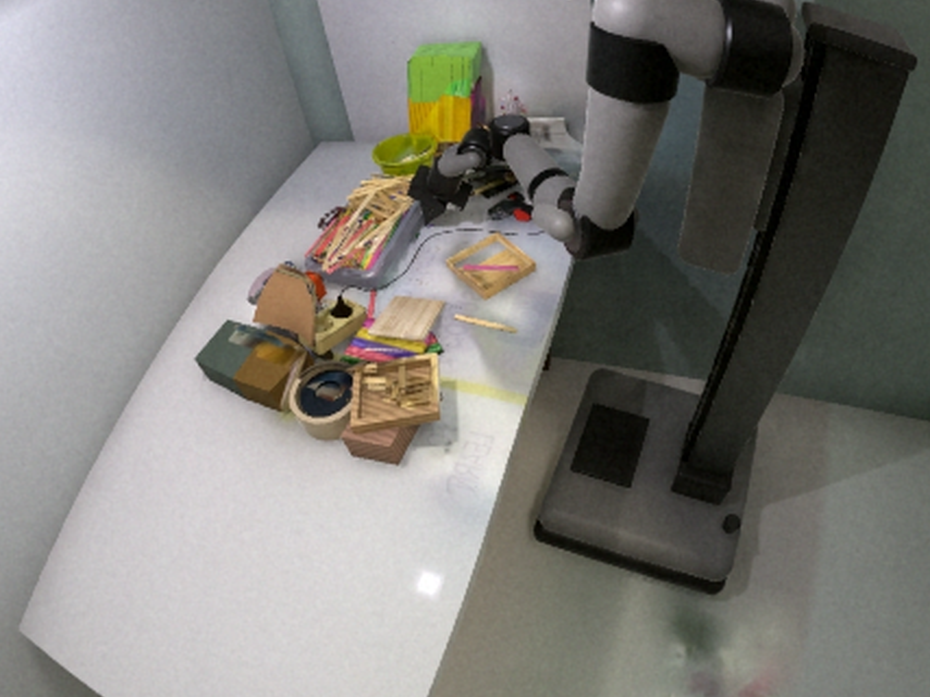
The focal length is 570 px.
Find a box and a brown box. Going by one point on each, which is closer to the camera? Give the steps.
Box: pixel (245, 349), depth ≈ 82.7 cm
Brown box: pixel (377, 434), depth ≈ 72.0 cm
Comparison: 72.0 < 82.7
Closer to the camera: brown box
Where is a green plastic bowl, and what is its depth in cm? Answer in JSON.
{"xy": [395, 144], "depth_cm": 106.9}
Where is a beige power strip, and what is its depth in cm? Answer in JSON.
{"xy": [332, 332], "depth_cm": 82.5}
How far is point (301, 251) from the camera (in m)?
1.03
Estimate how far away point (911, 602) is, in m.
1.17
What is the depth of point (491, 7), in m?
0.90
